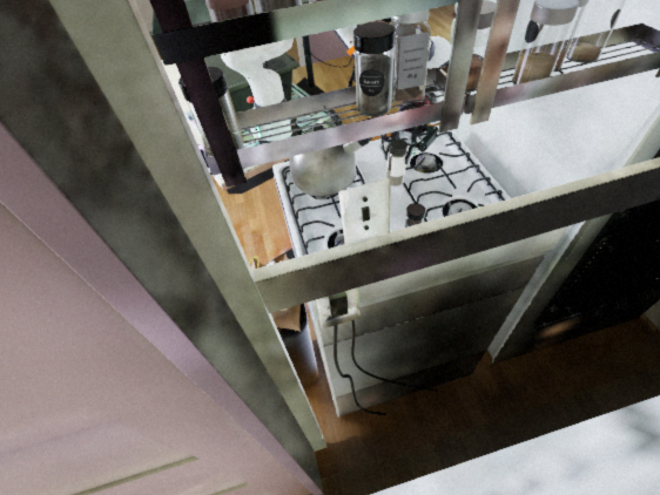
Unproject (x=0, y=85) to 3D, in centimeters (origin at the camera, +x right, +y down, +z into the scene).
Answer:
(-16.9, -8.3, 18.9)

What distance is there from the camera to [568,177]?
90.6cm

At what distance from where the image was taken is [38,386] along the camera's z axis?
374 mm

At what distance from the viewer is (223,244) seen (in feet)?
1.625

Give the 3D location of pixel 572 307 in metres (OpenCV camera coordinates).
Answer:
(0.855, 0.213, 1.304)

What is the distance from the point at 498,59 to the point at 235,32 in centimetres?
28.2

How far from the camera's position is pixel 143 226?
330 mm

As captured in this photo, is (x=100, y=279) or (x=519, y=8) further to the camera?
(x=519, y=8)

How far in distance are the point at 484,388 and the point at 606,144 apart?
1147 mm

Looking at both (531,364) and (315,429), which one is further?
(531,364)

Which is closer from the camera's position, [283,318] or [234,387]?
[234,387]

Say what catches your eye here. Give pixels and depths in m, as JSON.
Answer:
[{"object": "spice jar", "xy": [222, 82], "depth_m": 0.362}, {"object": "savory jar", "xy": [375, 54], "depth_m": 0.397}]

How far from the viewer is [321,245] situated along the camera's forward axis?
994mm

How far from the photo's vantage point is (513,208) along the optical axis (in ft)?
2.022

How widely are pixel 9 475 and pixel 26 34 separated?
0.629 meters

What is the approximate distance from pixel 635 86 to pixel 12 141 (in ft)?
2.991

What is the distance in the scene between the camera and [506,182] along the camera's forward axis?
116.4 centimetres

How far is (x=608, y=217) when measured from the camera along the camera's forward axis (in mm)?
895
